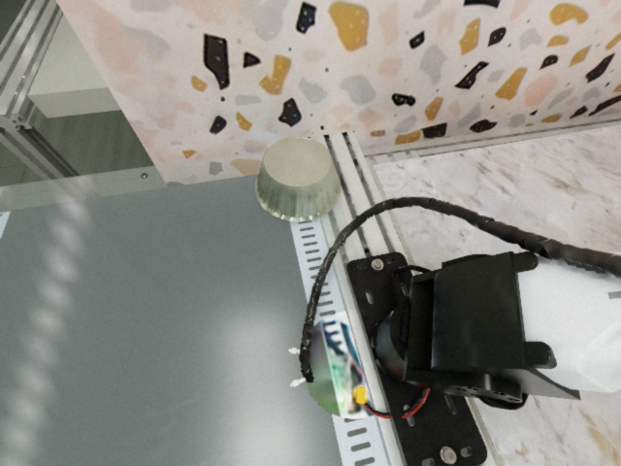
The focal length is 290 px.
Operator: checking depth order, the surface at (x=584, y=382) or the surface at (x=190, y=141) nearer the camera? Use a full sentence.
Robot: Between the surface at (x=584, y=382) and the surface at (x=190, y=141), the one closer to the camera is the surface at (x=584, y=382).
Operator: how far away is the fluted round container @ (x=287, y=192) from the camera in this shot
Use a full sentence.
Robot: The fluted round container @ (x=287, y=192) appears at a camera distance of 13.5 inches.
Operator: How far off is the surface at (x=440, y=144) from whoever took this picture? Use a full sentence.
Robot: The image puts the surface at (x=440, y=144) at a depth of 19.8 inches.
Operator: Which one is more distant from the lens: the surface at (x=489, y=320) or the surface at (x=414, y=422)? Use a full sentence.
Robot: Of the pair the surface at (x=489, y=320) and the surface at (x=414, y=422), the one farther out is the surface at (x=414, y=422).
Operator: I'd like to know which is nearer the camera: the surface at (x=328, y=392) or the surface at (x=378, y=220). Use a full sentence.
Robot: The surface at (x=328, y=392) and the surface at (x=378, y=220) differ in depth, and the closer of them is the surface at (x=328, y=392).
